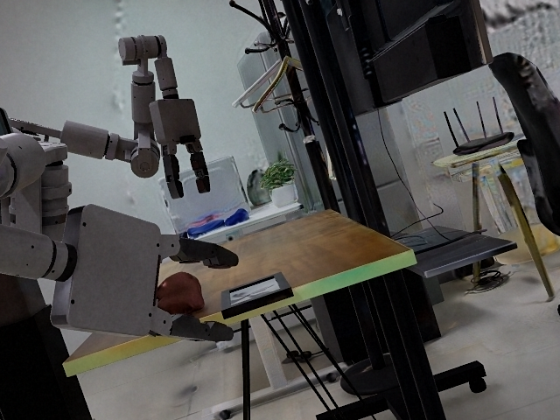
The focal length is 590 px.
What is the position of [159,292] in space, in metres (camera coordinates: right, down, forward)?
(-0.218, 0.150, 1.069)

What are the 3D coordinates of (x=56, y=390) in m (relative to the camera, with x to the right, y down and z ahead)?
(-0.498, 0.403, 1.310)

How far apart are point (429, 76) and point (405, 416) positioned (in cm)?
111.7

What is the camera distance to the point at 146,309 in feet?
2.574

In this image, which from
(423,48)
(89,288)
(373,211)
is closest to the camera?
(89,288)

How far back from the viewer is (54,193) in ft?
2.906

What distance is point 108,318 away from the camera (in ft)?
2.416

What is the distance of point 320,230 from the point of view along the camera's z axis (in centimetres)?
156.4

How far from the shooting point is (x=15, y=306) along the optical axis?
1.295m

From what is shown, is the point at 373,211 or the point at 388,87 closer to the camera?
the point at 388,87

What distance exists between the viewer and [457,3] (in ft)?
3.405

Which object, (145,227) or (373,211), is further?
(373,211)

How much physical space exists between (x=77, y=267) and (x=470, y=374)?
1.617m

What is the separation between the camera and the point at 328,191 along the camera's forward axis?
2.287m

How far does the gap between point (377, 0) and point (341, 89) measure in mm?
222

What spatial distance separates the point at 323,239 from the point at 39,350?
27.01 inches

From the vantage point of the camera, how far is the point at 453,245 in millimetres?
1512
